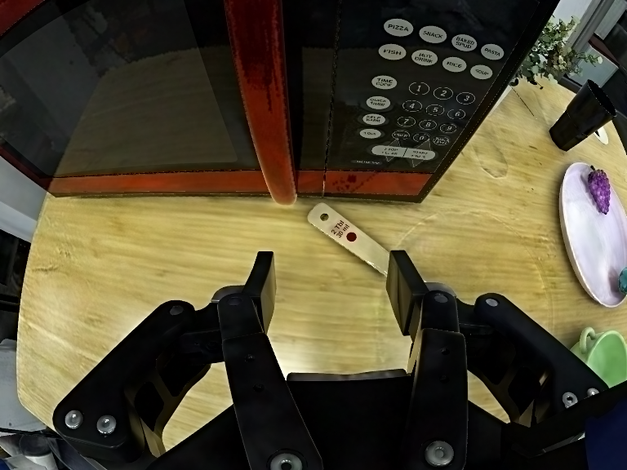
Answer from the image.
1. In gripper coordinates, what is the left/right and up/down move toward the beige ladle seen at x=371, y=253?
4.8 cm to the right, 5.0 cm down
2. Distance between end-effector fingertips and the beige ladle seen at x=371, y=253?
about 14.1 cm
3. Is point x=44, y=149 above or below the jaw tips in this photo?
above
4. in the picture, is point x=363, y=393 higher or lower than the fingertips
lower
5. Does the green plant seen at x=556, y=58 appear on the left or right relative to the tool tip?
right
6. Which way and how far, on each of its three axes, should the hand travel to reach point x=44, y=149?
27.3 cm to the left, 8.0 cm up, 7.1 cm forward
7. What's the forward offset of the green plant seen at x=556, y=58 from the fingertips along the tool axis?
about 14.0 cm
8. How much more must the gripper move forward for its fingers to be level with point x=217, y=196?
about 17.5 cm
